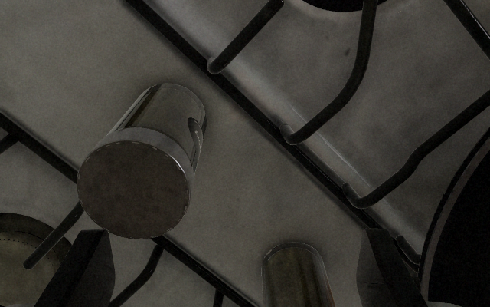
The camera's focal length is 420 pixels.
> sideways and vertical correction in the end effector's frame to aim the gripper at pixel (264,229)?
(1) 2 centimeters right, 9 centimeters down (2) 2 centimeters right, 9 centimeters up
(1) 2 centimeters right, 9 centimeters down
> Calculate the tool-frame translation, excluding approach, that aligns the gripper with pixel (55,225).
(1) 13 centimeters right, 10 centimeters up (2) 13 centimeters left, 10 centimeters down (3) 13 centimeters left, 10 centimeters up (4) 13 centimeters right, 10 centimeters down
(2) 13 centimeters left, 10 centimeters down
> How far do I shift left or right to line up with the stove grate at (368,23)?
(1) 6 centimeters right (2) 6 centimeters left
(1) 6 centimeters right
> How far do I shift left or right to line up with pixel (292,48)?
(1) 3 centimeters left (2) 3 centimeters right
(2) 3 centimeters right
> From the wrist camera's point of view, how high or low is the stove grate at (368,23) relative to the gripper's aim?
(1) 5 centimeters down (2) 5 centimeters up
(2) 5 centimeters up
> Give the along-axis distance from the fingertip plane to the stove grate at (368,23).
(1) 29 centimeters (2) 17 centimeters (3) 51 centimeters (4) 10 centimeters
(4) 10 centimeters
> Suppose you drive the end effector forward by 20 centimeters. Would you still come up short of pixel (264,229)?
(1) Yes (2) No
(2) No
